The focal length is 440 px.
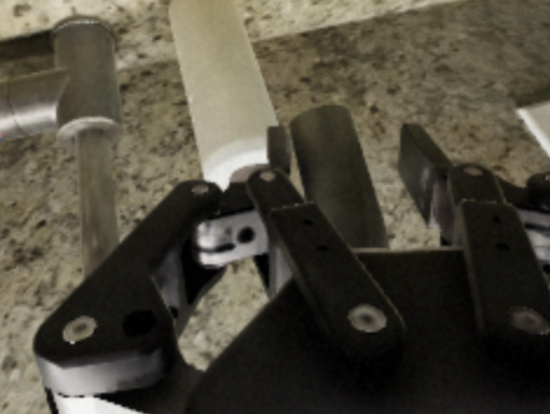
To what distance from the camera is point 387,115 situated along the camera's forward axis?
397mm

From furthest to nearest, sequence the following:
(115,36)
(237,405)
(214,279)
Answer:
(115,36)
(214,279)
(237,405)

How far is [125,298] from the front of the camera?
0.279 feet

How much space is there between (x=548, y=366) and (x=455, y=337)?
1.3 cm

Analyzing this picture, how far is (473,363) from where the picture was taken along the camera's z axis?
76 millimetres

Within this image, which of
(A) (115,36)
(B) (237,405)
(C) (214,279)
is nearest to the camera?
(B) (237,405)

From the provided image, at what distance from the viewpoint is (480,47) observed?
1.407 feet

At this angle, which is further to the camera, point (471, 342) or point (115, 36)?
point (115, 36)

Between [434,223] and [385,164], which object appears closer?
[434,223]

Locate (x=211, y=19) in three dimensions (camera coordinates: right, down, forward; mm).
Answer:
(-50, -148, 318)

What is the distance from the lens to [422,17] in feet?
1.452

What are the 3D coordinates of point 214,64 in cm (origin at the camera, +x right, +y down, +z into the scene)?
(-4.5, -10.6, 30.3)

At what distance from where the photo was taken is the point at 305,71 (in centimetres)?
41.3

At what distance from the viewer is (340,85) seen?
0.408 metres

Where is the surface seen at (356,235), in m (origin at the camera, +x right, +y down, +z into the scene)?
(0.025, 0.006, 0.140)

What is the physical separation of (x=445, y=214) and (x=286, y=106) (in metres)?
0.287

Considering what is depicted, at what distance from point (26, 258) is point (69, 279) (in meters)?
0.039

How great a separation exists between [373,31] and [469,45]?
0.320ft

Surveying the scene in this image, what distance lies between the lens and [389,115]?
39.7 centimetres

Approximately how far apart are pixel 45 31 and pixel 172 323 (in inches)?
14.11

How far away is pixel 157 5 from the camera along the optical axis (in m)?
0.349
